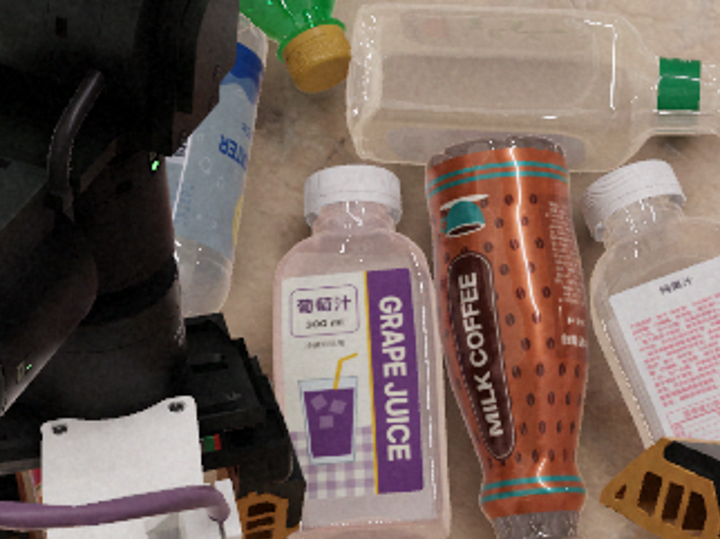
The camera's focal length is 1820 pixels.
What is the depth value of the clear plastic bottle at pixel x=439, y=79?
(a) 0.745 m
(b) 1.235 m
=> a
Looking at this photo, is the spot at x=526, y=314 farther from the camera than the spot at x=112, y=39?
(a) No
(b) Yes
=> b
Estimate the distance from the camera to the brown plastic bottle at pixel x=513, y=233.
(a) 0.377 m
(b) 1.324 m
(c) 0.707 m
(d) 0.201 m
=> c
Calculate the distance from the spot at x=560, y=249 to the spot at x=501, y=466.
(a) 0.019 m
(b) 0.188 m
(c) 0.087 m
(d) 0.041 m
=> c
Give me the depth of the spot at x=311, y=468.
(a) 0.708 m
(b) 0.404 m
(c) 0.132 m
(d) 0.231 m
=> a
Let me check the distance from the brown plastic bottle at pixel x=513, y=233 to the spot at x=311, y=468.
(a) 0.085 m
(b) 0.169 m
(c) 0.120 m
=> c
